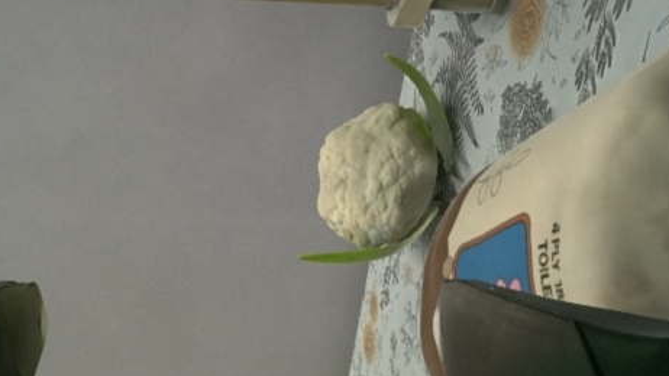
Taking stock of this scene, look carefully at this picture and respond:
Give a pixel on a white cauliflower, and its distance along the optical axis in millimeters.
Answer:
[396, 178], 502 millimeters

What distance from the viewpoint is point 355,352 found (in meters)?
0.77

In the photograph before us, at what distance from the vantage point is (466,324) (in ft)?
0.40

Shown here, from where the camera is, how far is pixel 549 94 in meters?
0.40

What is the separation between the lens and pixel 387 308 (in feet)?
2.19

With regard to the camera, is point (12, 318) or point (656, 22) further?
point (656, 22)

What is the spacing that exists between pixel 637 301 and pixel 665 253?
1.3cm

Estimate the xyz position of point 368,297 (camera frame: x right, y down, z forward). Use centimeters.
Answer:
(3.2, 10.6, 72.8)

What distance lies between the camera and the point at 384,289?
678mm

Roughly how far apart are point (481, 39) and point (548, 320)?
414 millimetres

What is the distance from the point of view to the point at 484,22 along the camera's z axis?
48.2cm

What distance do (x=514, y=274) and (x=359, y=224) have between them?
1.036 ft

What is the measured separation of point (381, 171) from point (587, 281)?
1.104ft

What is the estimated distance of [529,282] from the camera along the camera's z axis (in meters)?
0.19

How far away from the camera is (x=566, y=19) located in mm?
388

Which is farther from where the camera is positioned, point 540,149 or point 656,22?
point 656,22

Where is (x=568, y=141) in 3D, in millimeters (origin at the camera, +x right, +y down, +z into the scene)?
(59, -12, 197)
